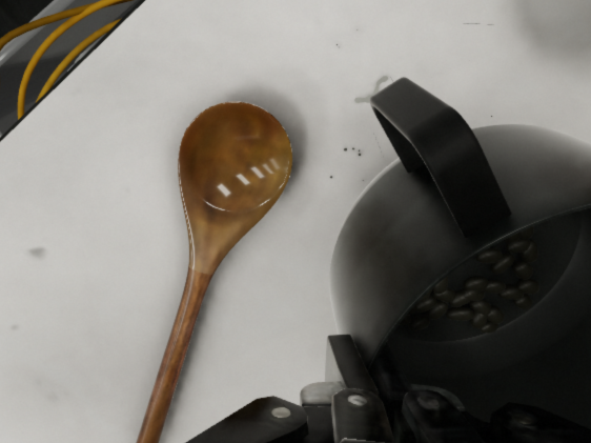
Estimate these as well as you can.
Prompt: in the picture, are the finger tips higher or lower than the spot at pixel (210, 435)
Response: higher

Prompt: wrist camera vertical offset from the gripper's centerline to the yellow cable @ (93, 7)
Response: 0.158 metres up

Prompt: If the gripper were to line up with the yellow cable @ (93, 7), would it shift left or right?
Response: left

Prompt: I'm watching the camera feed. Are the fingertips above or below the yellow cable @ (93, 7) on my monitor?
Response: below

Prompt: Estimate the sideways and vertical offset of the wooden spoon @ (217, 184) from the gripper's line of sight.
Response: 0.048 metres to the left, 0.046 metres up

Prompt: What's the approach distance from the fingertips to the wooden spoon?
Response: 0.081 metres

